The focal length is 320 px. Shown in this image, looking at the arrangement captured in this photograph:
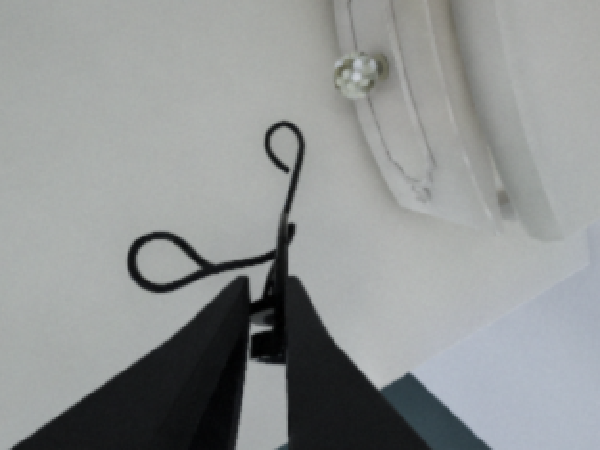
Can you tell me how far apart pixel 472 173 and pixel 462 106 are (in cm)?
2.8

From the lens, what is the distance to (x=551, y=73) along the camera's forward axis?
0.114m

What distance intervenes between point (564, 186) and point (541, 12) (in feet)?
0.210

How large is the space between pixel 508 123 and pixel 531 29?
0.032 m

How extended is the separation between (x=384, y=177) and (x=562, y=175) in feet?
0.329

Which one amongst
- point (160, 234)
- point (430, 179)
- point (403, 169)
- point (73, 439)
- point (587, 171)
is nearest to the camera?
point (73, 439)

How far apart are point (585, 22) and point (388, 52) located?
7.2 centimetres

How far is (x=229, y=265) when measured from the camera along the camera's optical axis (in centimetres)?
10.2

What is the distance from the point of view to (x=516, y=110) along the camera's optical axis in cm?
11.4

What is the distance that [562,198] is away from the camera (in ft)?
0.410

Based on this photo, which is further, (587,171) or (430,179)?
(430,179)

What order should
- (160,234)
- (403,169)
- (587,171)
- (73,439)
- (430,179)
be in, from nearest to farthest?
(73,439)
(160,234)
(587,171)
(430,179)
(403,169)

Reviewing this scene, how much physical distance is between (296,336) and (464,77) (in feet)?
0.411

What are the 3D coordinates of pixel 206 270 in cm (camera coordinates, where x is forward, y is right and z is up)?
(10.1, -3.0, -1.4)

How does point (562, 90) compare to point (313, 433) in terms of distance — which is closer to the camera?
point (313, 433)

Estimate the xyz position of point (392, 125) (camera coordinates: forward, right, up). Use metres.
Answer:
(0.170, 0.049, 0.055)

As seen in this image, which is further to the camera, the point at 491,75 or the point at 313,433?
the point at 491,75

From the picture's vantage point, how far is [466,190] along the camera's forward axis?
144 millimetres

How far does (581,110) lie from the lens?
0.122m

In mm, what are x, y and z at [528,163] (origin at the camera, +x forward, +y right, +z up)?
(121, 86, 24)

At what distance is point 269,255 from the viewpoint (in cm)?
10.4

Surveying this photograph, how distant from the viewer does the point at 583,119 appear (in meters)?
0.123

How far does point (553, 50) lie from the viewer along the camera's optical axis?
113 mm
